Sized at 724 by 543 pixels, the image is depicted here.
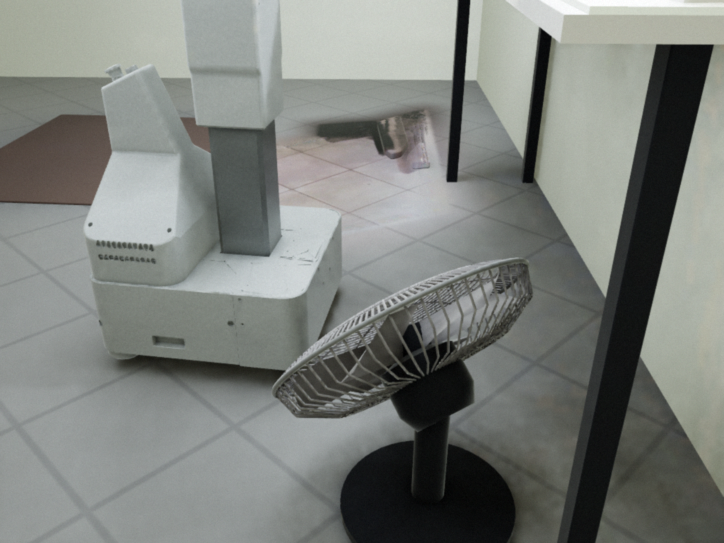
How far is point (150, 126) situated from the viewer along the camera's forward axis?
151.5 cm

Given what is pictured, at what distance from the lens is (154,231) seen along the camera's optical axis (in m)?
1.44

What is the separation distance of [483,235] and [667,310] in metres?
0.84

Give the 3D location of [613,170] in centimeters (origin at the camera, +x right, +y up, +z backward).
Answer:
(69.3, 27.8, -186.0)

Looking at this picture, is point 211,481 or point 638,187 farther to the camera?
point 211,481

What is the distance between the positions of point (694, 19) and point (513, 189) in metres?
2.05

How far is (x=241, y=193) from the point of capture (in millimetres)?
1538

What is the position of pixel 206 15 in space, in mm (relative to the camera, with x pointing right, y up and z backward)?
(-308, 507, -1334)

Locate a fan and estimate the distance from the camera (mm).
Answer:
(441, 478), 1173 mm

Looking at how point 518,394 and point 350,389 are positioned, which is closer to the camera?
point 350,389

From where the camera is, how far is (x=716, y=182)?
1298mm

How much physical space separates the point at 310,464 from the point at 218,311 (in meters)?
0.39

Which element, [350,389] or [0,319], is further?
[0,319]

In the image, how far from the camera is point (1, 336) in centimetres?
172.7

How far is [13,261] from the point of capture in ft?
6.88

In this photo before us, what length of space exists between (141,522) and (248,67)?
0.89 meters

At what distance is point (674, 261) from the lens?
4.846 ft

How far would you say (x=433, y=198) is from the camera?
101.35 inches
